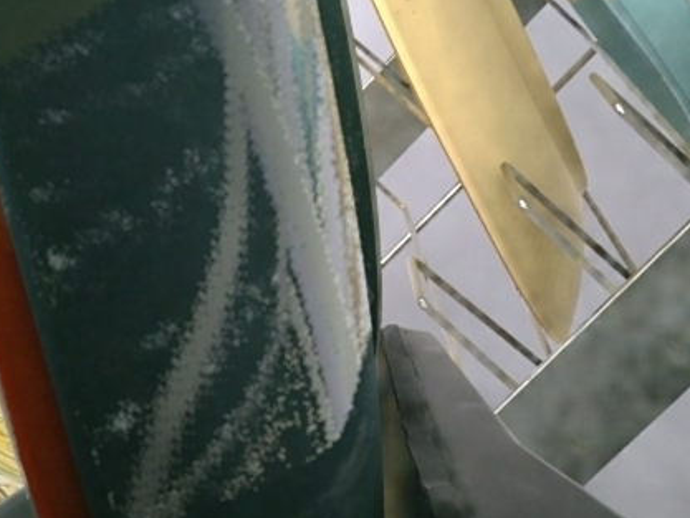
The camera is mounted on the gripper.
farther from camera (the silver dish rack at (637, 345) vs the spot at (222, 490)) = silver dish rack at (637, 345)
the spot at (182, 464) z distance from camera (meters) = 0.07
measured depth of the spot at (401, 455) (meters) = 0.12
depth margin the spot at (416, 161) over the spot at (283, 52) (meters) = 0.60
